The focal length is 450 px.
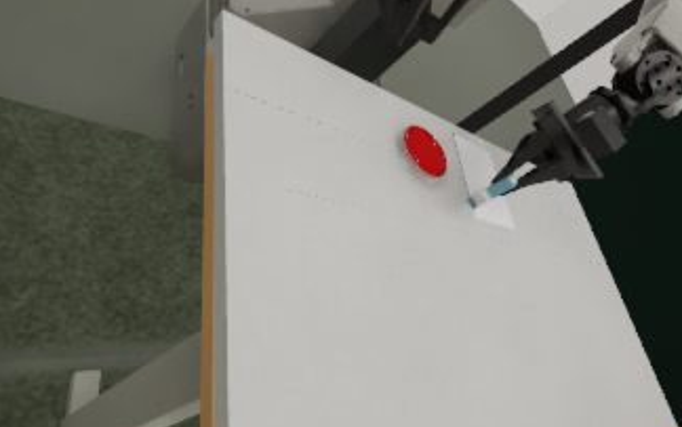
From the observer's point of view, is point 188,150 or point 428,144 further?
point 188,150

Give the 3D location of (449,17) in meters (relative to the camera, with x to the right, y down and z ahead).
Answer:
(0.120, -0.220, 0.475)

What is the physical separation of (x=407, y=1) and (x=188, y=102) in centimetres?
56.7

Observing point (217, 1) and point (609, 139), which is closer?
point (609, 139)

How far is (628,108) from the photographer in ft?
1.425

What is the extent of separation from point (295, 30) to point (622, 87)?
83.2 cm

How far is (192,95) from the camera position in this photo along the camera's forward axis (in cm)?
110.0

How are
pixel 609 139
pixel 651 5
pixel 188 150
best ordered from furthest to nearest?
1. pixel 188 150
2. pixel 651 5
3. pixel 609 139

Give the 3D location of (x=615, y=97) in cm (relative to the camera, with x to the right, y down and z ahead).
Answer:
(29.8, -12.6, 43.9)

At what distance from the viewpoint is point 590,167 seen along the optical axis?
0.453 metres

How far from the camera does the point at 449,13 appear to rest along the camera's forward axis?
0.474m

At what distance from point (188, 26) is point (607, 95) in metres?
1.116

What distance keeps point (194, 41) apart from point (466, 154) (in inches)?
32.73

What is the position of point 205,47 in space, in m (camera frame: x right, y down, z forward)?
(-0.314, -0.396, 1.102)

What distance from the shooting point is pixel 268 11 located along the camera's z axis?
106.3 cm

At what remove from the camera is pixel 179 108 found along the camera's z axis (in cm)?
115.2

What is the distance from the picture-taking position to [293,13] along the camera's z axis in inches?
42.58

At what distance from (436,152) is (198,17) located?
0.884 m

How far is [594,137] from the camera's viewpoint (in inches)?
15.29

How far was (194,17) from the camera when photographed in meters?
1.215

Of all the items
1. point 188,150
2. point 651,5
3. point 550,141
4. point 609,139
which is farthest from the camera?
point 188,150

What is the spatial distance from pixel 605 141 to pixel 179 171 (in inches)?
37.61
